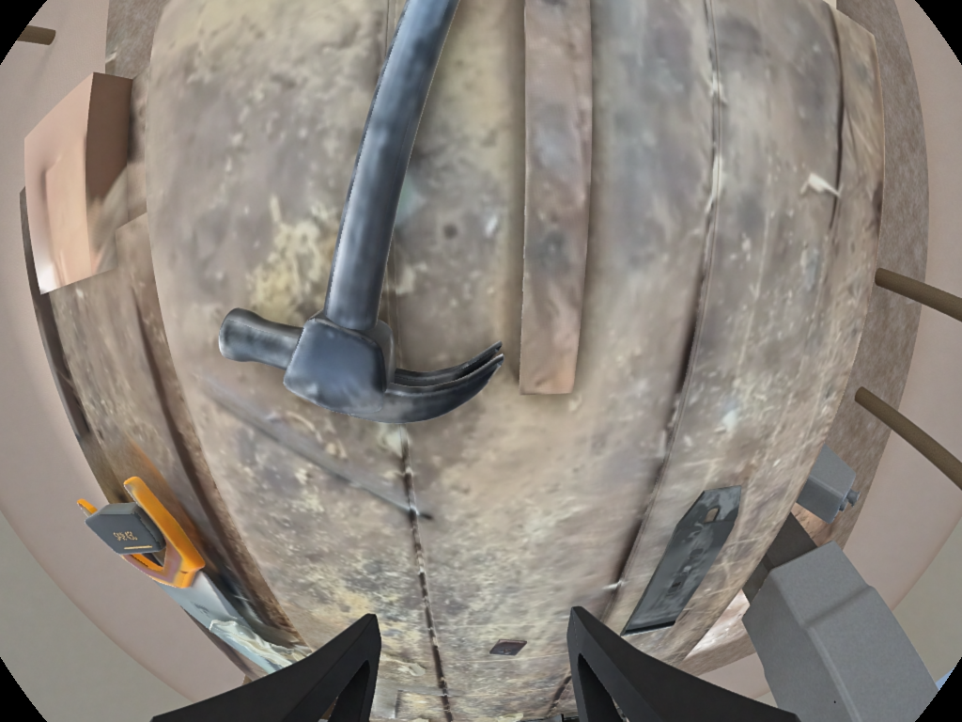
What's the move from fingertips to the pinkish-tan wooden block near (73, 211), per gripper axis?

Left by 9.8in, then up by 6.5in, then forward by 2.2in

What is the depth gap between the gripper fingertips and the long grey metal blade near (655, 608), along the approach direction only?

5.4in

What forward distance along the gripper's pointing direction separates the fingertips from the brown wooden strip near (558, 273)?

2.3in

How deep is the hand saw near (141, 522) relative to the fingertips, in the gripper's pointing direction?

3.9in

How far forward until the jaws are level with the surface at (349, 254)?

1.7in

